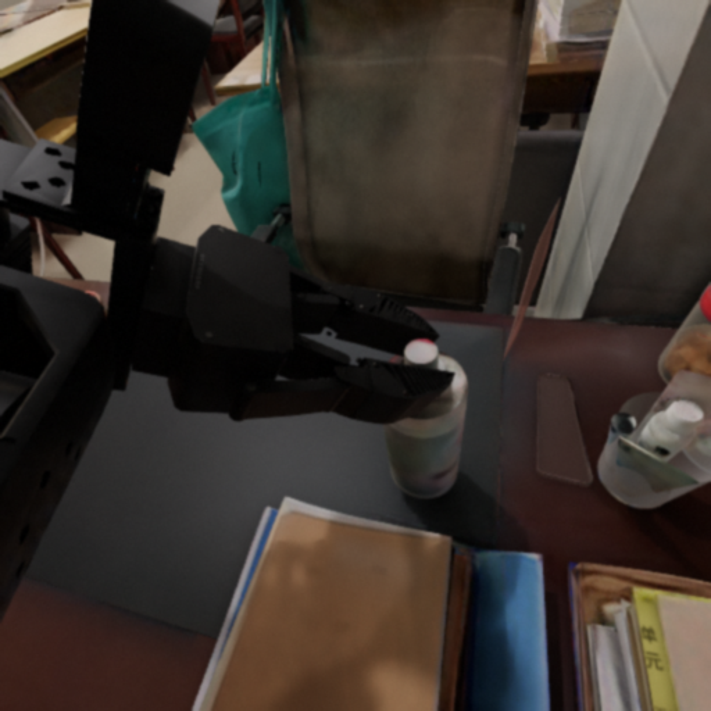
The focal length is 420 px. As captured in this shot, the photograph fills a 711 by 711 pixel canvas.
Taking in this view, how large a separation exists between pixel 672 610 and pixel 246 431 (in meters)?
0.382

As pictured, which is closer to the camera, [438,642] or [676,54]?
[438,642]

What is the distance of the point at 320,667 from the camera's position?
0.888 feet

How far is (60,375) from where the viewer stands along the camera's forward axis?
4.94 inches

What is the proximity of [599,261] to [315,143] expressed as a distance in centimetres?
59.1

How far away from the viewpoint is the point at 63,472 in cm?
13.7

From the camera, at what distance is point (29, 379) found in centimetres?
13.2

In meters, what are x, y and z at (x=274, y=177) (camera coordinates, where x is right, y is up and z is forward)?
(-0.182, 0.401, 0.935)

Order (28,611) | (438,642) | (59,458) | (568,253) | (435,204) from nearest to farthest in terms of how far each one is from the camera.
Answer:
(59,458) → (438,642) → (28,611) → (435,204) → (568,253)

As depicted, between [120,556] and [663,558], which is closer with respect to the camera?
[663,558]

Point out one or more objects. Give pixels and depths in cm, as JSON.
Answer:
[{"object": "flat grey-brown slab", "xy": [557, 400], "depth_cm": 43.0}, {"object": "teal tote bag", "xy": [247, 159], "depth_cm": 87.5}]

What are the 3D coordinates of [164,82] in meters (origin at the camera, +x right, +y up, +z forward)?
(-0.053, 0.075, 0.115)

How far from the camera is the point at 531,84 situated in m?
1.127

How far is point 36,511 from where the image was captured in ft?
0.401

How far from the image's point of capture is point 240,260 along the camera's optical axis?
0.676 feet

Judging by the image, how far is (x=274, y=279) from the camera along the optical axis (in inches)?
8.21

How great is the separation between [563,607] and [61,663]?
0.413 meters

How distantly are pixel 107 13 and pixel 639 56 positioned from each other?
32.02 inches
